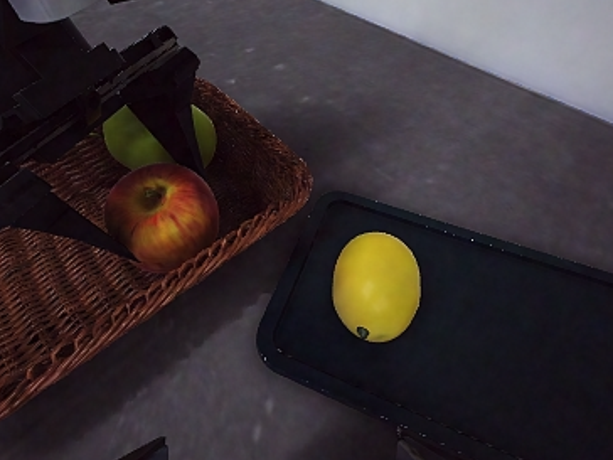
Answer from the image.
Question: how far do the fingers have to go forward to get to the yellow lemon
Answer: about 0.076 m

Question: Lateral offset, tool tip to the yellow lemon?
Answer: 0.062 m to the right

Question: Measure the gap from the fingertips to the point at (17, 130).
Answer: about 0.179 m

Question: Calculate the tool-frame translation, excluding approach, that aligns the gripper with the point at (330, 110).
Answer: 0.052 m to the right and 0.240 m up

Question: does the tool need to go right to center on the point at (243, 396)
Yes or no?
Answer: no

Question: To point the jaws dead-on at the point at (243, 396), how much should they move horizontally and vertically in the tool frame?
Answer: 0.028 m to the left and 0.025 m down

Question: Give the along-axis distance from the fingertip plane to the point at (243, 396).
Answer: about 0.107 m

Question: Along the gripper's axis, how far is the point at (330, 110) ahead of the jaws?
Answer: about 0.247 m

